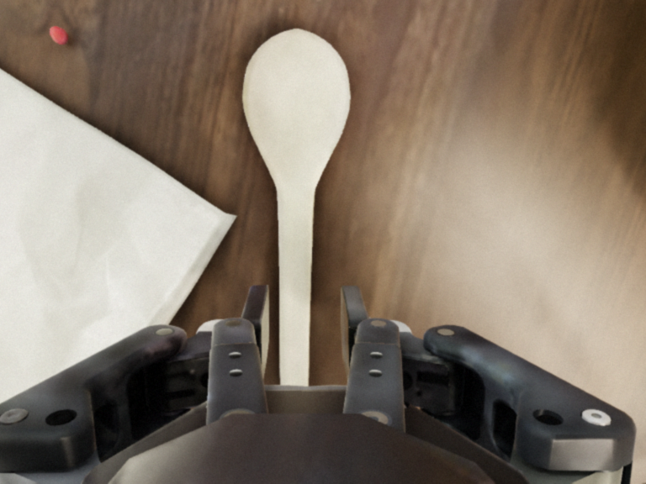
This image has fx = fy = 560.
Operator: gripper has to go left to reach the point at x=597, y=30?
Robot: no
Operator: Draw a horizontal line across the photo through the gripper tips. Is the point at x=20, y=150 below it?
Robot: No.
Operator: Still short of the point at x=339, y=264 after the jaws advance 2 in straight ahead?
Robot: no
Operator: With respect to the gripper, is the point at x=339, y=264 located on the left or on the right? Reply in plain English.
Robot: I'd say right.
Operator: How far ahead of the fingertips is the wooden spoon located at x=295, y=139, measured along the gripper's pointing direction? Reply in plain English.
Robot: The wooden spoon located at x=295, y=139 is 0.7 in ahead.
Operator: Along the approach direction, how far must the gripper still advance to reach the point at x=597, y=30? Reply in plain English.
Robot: 0.7 in more.
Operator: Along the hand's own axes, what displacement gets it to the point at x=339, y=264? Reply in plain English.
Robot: In the gripper's frame, the offset from the fingertips to the point at x=339, y=264 is 0.5 in to the right, 0.5 in up and 0.8 in forward.
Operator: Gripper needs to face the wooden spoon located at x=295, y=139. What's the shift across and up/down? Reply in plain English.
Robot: 0.1 in to the left and 2.4 in up should do it.
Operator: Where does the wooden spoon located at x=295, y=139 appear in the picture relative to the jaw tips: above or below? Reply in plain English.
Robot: In the picture, the wooden spoon located at x=295, y=139 is above the jaw tips.
